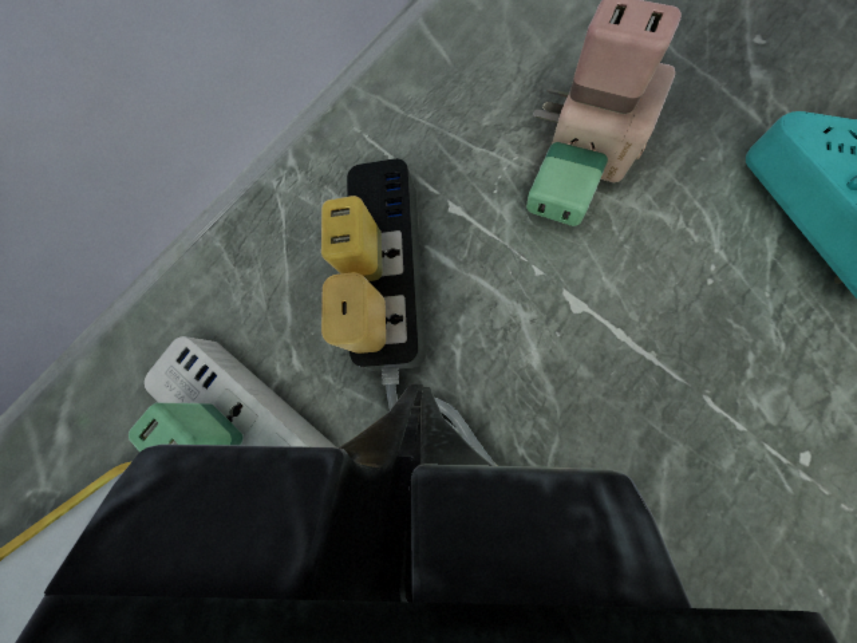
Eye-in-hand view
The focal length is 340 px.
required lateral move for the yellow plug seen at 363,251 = left
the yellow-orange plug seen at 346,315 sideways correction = left by 45 millimetres
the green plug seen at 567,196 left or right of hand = right
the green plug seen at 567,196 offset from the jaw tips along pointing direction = 145 millimetres
